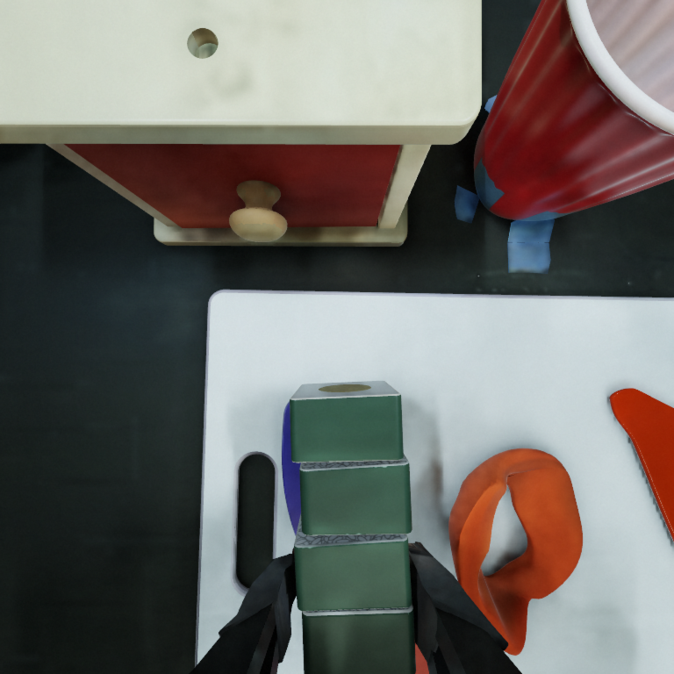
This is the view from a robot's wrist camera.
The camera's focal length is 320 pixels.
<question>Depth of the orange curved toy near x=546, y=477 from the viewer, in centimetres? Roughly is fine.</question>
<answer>17 centimetres.</answer>
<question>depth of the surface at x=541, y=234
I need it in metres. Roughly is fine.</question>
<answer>0.19 metres.</answer>
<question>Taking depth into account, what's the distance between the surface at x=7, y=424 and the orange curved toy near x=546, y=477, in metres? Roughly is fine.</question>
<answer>0.32 metres.</answer>
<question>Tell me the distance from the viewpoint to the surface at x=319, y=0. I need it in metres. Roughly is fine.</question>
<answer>0.09 metres.</answer>
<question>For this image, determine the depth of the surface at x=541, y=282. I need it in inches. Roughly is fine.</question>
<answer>8 inches.</answer>
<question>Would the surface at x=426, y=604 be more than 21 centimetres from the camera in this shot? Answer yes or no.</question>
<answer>No.</answer>
